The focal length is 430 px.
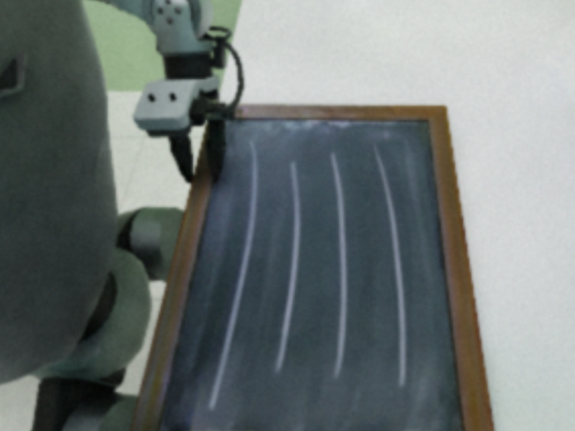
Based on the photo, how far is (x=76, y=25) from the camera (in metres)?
0.220

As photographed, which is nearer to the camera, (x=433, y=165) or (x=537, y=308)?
(x=537, y=308)

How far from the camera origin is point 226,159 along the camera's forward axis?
20.16 inches

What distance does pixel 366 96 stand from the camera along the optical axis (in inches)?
21.62

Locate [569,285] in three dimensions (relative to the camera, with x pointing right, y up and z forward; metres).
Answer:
(0.270, -0.065, 0.402)

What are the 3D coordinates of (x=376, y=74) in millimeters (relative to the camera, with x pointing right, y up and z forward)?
(124, 194, 568)

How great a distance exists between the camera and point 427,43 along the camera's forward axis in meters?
0.587

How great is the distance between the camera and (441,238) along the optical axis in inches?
17.05

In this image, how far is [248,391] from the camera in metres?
0.382

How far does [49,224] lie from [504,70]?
560mm

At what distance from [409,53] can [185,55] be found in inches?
12.85

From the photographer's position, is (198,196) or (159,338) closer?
(159,338)

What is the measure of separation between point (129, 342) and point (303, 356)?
188mm

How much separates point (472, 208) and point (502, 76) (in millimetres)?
213

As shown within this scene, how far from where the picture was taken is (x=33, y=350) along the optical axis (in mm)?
272

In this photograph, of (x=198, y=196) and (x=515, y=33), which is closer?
(x=198, y=196)

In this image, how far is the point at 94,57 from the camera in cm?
24.2

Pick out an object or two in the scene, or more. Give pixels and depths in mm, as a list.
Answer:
- brown framed chalkboard (313, 249): 443 mm
